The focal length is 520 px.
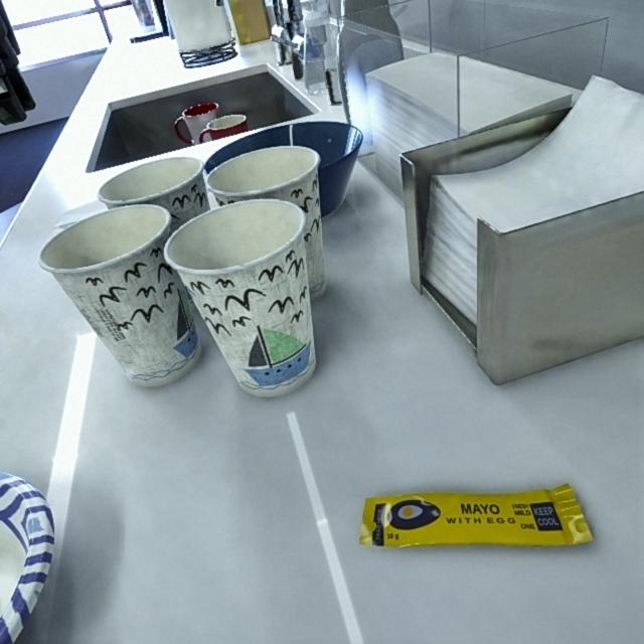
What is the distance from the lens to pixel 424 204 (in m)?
0.401

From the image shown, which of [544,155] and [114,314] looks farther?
[544,155]

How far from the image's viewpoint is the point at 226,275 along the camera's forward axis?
0.933ft

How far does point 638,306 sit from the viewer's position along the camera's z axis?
1.057ft

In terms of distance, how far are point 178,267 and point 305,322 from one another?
90 millimetres

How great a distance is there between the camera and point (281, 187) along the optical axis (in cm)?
35.9

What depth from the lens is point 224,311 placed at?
0.999 feet

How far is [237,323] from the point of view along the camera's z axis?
0.310 meters

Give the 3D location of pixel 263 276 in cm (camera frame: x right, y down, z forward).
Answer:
(-3.3, -2.6, 29.1)

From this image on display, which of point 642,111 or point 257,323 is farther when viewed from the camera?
point 642,111

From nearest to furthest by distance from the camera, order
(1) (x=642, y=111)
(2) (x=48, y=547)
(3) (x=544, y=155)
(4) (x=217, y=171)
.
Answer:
(2) (x=48, y=547) < (1) (x=642, y=111) < (3) (x=544, y=155) < (4) (x=217, y=171)

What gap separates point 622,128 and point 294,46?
817 mm

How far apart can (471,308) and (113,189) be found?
0.308m

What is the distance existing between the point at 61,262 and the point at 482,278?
280 millimetres

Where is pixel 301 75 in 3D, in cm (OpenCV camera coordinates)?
(-4.4, -51.9, 109.4)

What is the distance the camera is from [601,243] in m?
0.285

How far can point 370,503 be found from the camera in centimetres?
27.8

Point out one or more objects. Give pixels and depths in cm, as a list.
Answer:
- paper towel roll [198,21]: 138.9 cm
- yellow condiment packet [561,508]: 25.4 cm
- napkin holder [555,268]: 28.6 cm
- paper cup [256,258]: 36.8 cm
